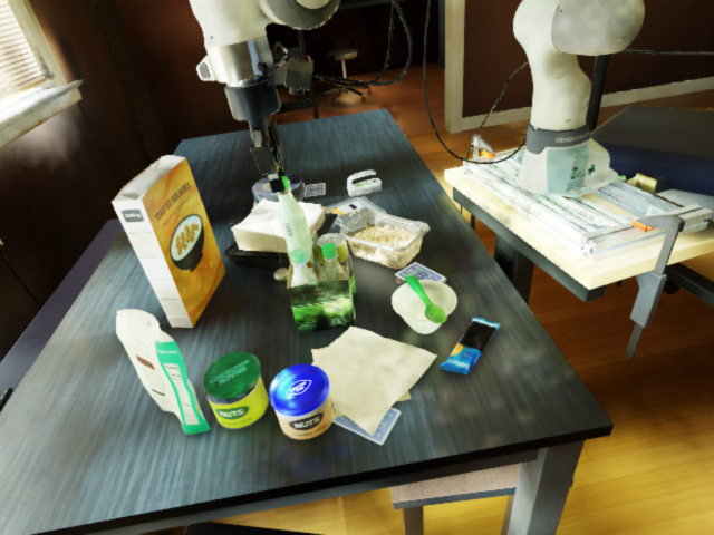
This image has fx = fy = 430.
For the black napkin holder tray at <238, 255> and the cereal box at <167, 241>, how much farther from the camera is the first in cm?
21 cm

I want to know how far the beige napkins at <372, 368> is from the camera. [cm]
73 cm

Camera distance of the snack packet at <473, 344> in cm?
74 cm

